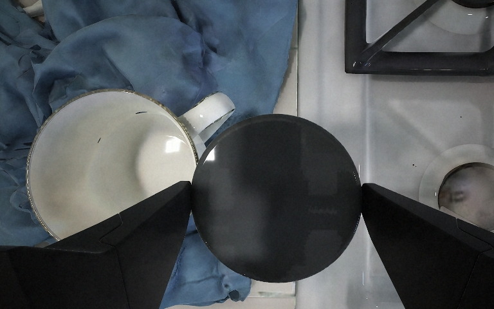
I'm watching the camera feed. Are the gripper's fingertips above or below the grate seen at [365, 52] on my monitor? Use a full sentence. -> The gripper's fingertips appear below the grate seen at [365, 52] in the photo.
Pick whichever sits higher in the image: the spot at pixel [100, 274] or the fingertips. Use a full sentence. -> The fingertips are higher in the image.
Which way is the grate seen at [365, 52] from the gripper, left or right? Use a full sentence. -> To grasp the grate, the jaws have to slide right.
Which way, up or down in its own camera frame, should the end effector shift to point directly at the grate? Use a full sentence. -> To point right at the grate, the image-frame shift for the gripper is up.
